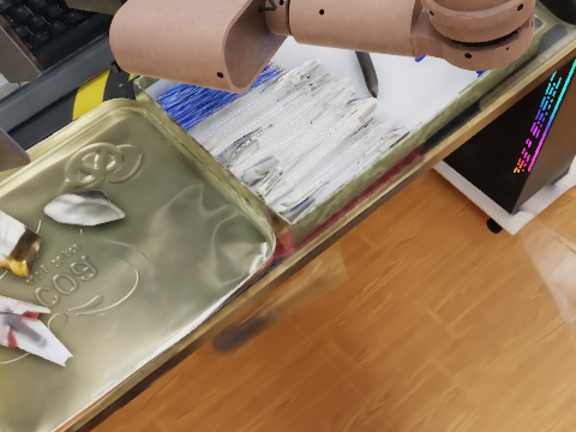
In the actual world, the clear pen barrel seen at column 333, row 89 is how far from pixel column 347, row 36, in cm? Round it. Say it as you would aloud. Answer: Sixteen centimetres
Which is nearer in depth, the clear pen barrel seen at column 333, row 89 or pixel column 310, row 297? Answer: The clear pen barrel seen at column 333, row 89
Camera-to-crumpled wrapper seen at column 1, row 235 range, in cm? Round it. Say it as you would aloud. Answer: Fifty-nine centimetres
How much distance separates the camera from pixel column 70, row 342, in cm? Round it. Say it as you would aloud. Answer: Fifty-six centimetres
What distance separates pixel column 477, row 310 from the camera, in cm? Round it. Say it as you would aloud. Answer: One hundred thirty-seven centimetres
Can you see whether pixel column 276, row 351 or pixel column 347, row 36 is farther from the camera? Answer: Pixel column 276, row 351
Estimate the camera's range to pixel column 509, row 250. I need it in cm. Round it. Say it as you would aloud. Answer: One hundred forty-three centimetres
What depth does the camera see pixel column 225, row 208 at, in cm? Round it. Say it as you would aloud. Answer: Sixty-two centimetres
